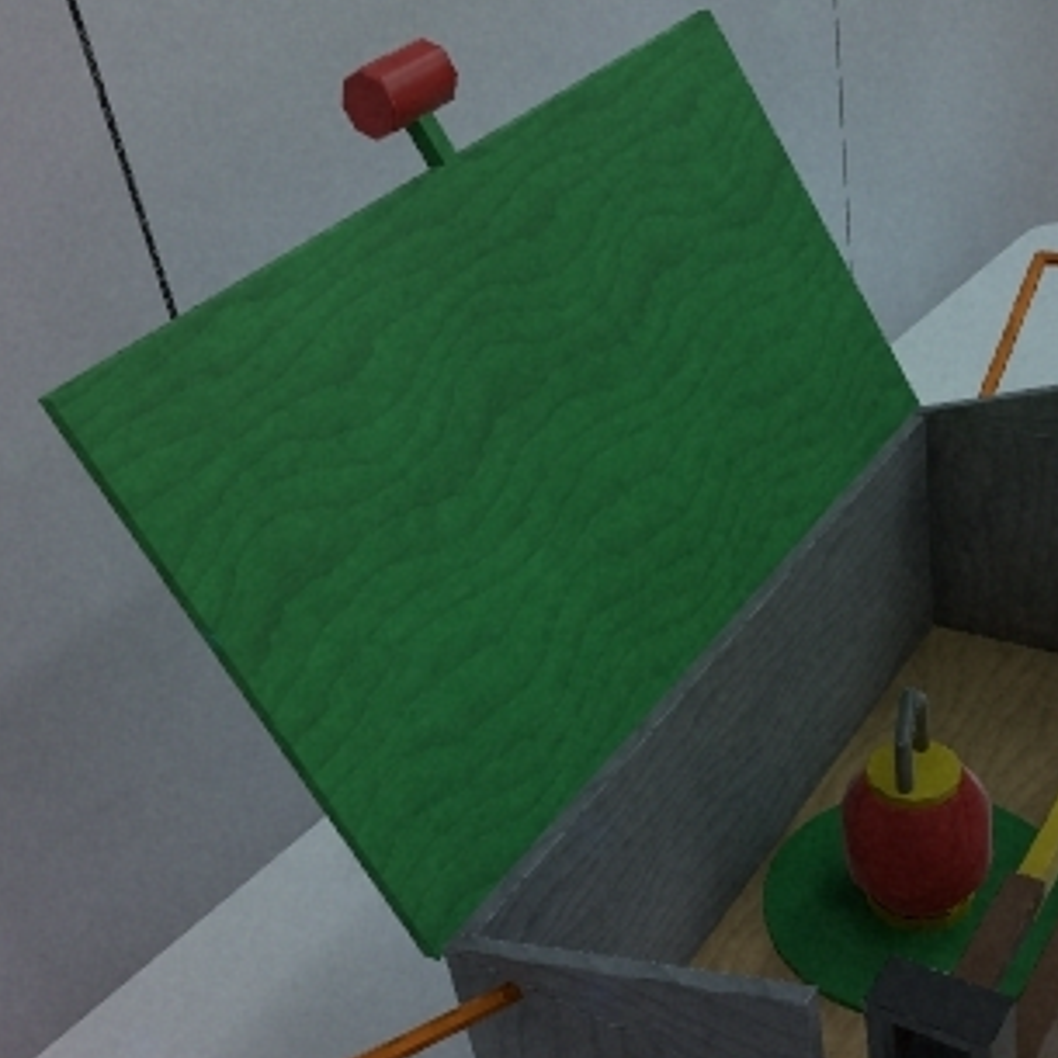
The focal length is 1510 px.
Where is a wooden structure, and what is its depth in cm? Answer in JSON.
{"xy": [549, 490], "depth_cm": 31.2}
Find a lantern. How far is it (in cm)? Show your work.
Location: (920, 872)
Edge pixels: (846, 859), (975, 777)
Span in the image = sqrt((975 - 846)^2 + (859 - 777)^2) = 153 px
Real span ≈ 3.4 cm
Distance = focal length * real span / span in the image = 1510 * 3.4 / 153 = 33.6 cm
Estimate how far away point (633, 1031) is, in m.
0.250
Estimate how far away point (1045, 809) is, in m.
0.371
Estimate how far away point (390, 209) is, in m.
0.298
